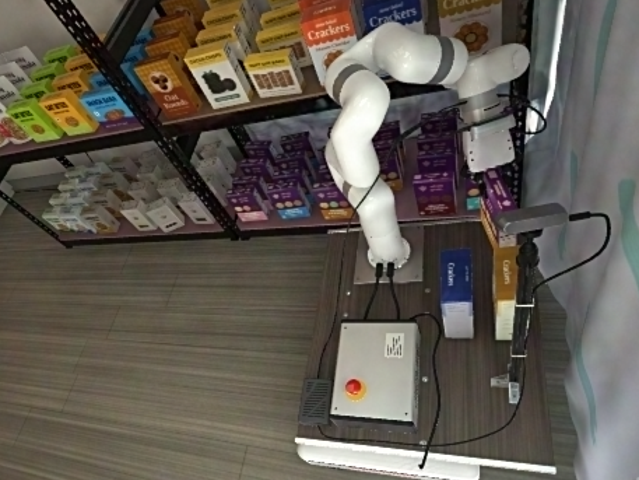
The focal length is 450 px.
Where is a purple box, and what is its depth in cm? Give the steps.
Location: (441, 202)
Edges: (415, 195), (455, 191)
Size in pixels = √((455 - 415)² + (195 - 191)²) = 40 px
Real size ≈ 14.0 cm
Depth = focal length · real size / size in pixels = 450 · 14.0 / 40 = 157.5 cm
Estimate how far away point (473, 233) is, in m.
1.321
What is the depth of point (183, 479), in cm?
170.9
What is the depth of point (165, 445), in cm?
181.1
